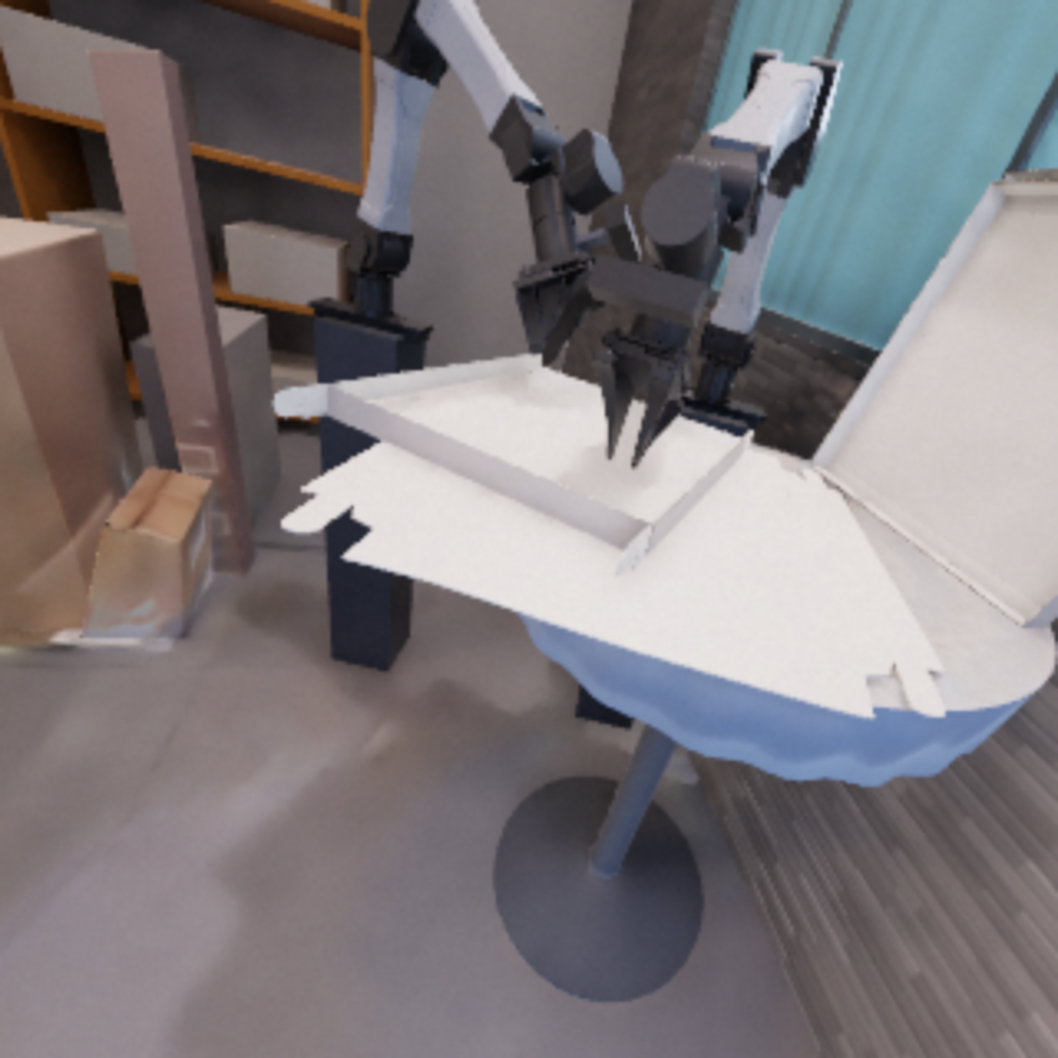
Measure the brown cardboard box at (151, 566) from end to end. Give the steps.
True size ≈ 38.8 cm
Opposite edges: (138, 637), (171, 470)
Apparent size = √((171 − 138)² + (637 − 470)²) = 170 px
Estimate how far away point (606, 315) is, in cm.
207.5
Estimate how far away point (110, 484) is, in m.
1.273
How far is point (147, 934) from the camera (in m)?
0.787
